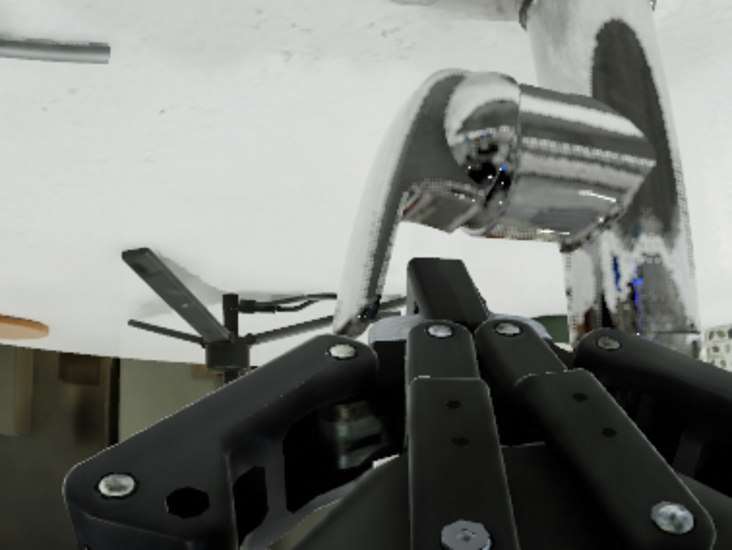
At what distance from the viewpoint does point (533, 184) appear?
173 mm

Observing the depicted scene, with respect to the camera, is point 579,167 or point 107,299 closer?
point 579,167

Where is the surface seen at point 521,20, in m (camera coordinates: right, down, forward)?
(0.052, -0.083, 0.223)

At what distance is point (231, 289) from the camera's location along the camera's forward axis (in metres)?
0.66

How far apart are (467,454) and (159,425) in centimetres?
4.4

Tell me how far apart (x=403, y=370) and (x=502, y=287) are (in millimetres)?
575

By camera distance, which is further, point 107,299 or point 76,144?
point 107,299

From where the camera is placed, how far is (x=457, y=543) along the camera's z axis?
7.4 cm

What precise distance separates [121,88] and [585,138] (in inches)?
7.23

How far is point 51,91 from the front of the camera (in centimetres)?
26.5

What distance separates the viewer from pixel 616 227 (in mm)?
184

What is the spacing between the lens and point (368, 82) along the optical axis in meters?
0.28

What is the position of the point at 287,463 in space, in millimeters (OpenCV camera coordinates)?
(-14, 34, 124)

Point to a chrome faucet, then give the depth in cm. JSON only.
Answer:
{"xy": [593, 188], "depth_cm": 17.9}

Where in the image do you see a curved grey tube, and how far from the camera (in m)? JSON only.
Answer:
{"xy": [55, 51], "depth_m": 0.227}

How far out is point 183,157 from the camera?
343 mm

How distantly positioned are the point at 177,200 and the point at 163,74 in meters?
0.15

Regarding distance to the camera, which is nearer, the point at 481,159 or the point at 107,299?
the point at 481,159

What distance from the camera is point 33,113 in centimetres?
28.2

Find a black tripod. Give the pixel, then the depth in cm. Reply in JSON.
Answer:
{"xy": [221, 345], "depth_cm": 64.3}
